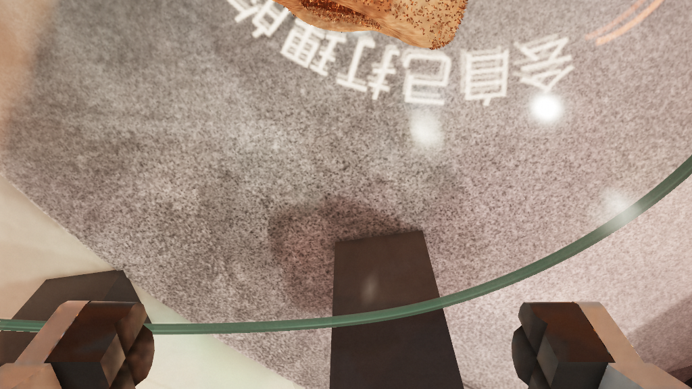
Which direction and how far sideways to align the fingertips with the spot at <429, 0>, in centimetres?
3.4 to the right

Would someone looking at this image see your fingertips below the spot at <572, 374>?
no

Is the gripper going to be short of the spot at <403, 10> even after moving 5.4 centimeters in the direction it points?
yes

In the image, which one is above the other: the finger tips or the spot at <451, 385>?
the finger tips

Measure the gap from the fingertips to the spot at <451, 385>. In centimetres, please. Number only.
42.4

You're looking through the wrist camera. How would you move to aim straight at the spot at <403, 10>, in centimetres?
2.4 to the right, 4.8 up

